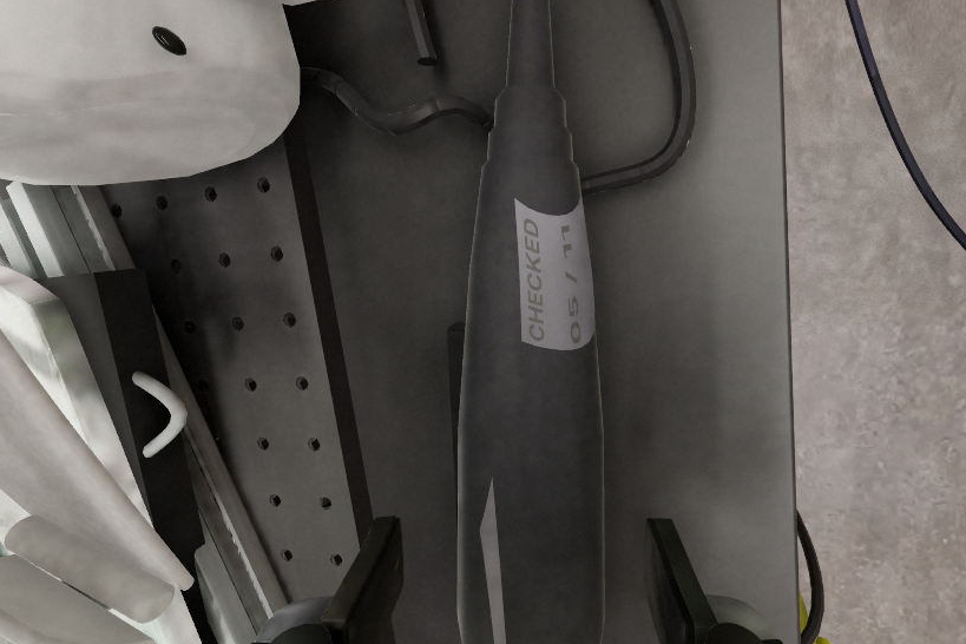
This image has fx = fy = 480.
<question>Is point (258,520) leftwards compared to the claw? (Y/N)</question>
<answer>Y</answer>
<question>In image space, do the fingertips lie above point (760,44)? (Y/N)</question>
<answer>N</answer>
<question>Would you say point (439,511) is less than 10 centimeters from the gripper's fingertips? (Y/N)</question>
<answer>Y</answer>
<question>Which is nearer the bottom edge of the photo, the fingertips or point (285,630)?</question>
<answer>point (285,630)</answer>
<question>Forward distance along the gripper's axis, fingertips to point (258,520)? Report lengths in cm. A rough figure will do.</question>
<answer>6 centimeters</answer>
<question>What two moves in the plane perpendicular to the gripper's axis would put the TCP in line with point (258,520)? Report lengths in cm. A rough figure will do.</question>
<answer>12 centimeters left, 4 centimeters down</answer>
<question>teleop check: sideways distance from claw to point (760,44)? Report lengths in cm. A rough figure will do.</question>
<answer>7 centimeters right</answer>
